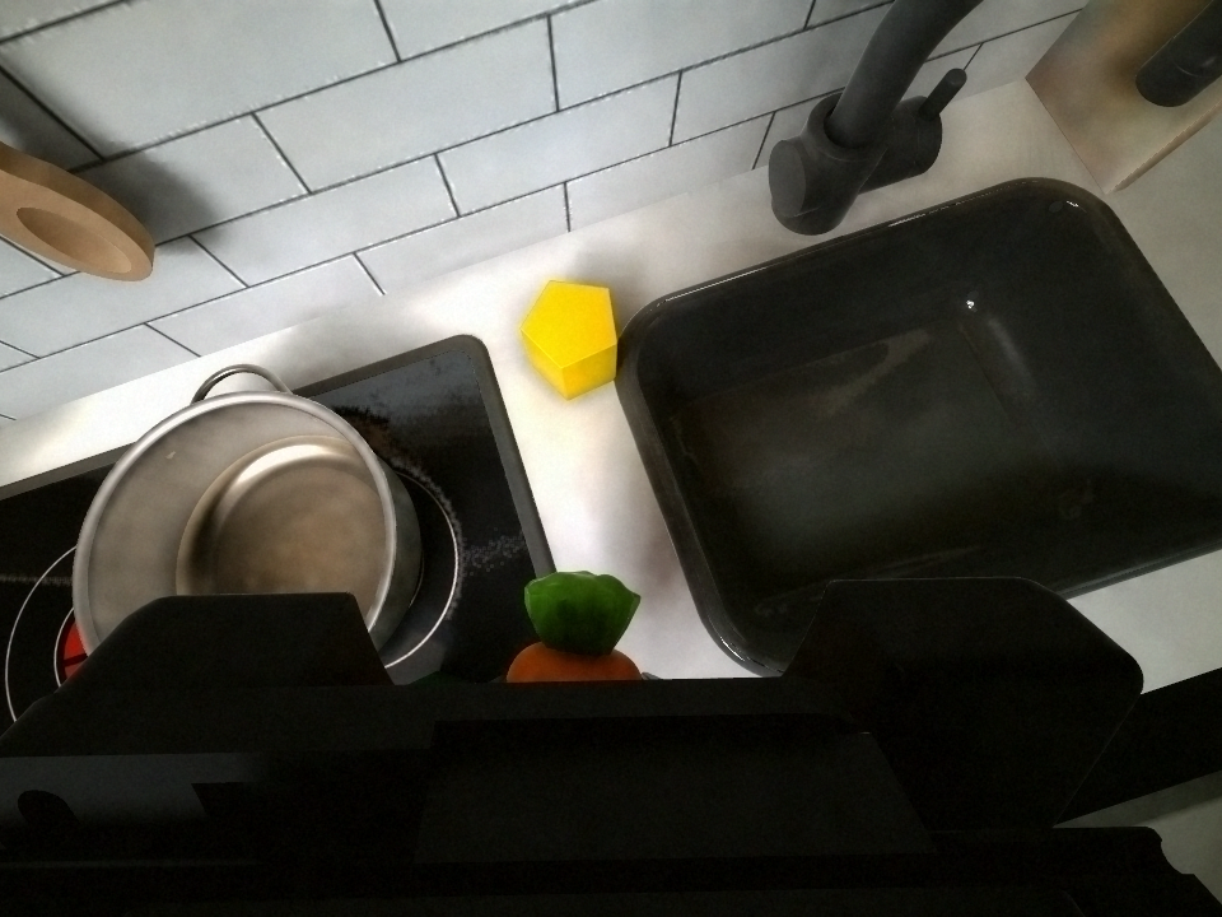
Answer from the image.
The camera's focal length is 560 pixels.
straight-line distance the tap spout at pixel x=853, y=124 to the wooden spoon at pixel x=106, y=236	0.26m
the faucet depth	0.23m
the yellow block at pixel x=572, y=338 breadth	0.04m
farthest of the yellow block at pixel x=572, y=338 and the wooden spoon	the yellow block
